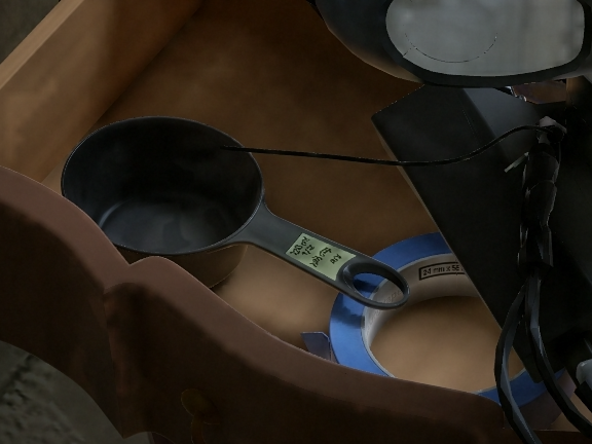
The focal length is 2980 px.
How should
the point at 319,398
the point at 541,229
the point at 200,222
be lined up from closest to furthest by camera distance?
1. the point at 541,229
2. the point at 319,398
3. the point at 200,222

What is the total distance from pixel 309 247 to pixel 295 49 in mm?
167

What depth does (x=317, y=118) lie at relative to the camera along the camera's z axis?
1401 millimetres

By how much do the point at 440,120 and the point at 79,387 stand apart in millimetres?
788

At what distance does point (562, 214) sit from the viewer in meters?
1.086

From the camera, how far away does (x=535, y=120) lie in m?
1.124

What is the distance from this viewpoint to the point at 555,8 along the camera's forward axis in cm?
101.0

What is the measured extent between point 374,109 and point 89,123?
0.134 m

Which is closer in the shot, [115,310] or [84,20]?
[115,310]

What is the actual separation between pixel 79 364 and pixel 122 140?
11.4 centimetres

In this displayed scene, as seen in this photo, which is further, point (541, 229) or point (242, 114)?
point (242, 114)

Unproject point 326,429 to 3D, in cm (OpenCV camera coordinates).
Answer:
(1.2, 8.3, 119.2)

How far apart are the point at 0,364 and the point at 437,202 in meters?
0.829

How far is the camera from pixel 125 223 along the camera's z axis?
4.455 feet

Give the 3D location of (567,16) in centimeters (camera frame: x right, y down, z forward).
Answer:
(9.2, -7.0, 101.3)

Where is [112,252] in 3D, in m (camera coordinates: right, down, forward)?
(-0.076, 0.013, 1.236)

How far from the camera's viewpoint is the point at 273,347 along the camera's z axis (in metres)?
1.197

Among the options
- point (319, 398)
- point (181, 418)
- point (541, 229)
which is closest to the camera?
point (541, 229)

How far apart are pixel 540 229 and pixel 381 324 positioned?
26.5cm

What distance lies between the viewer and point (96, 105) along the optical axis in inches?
55.12

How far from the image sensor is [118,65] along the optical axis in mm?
1405

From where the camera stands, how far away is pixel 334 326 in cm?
127.9

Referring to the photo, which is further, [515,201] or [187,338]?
[187,338]
